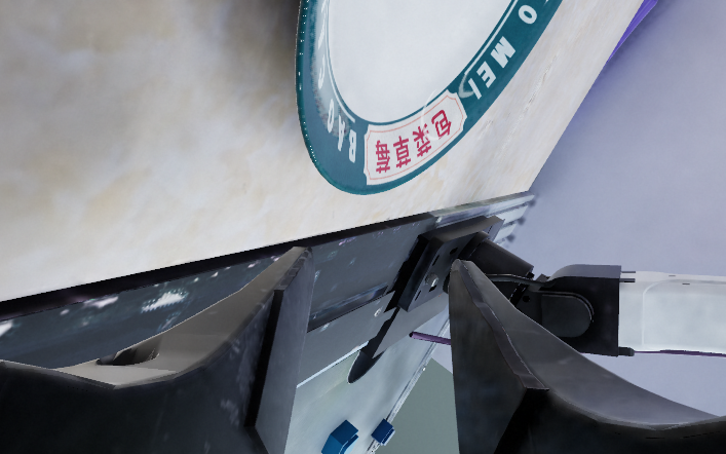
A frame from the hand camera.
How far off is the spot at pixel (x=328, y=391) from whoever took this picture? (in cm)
48
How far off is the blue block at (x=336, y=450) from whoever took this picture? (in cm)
59
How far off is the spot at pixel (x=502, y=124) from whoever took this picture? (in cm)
45
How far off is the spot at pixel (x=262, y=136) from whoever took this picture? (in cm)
20
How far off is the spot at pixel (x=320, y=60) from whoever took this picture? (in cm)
15
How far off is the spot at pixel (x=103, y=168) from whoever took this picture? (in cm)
15
